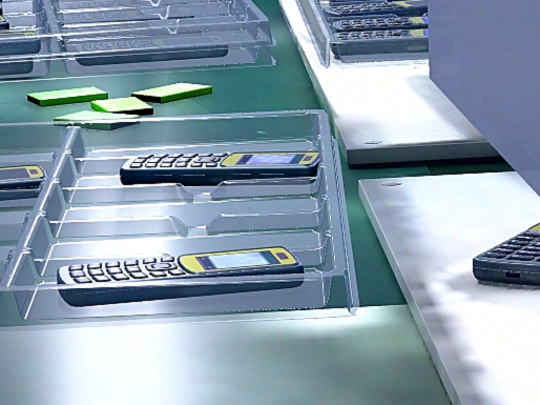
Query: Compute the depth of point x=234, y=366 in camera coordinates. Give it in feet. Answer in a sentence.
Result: It's roughly 3.8ft from the lens.
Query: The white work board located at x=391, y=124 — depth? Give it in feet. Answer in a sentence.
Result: That's 5.6ft.
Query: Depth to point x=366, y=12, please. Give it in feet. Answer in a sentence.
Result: It's 7.0ft away.
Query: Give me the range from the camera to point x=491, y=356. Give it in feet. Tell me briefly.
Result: 3.7ft or so.
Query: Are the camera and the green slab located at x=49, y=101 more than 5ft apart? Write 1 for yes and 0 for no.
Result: 1
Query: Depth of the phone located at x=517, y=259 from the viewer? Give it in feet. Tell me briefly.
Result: 4.1ft from the camera.
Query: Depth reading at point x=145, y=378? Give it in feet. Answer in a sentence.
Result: Point x=145, y=378 sits about 3.8ft away.
